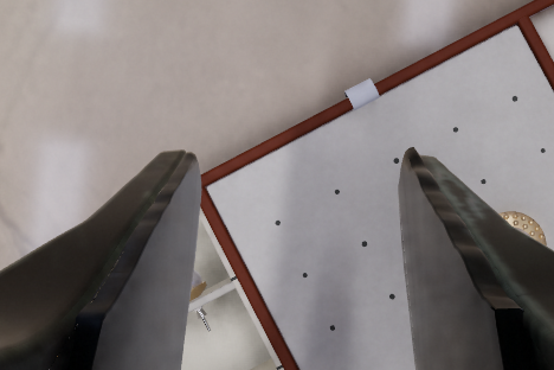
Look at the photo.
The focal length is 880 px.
aim check on point (x=404, y=116), tolerance 39 millimeters
Return a boolean.
False

How far does the hand need to go straight ahead to be even with point (x=404, y=116)?
46 millimeters.

From the tips of the fingers, how far is it to point (x=205, y=192)?
Around 76 millimeters, I'd say.

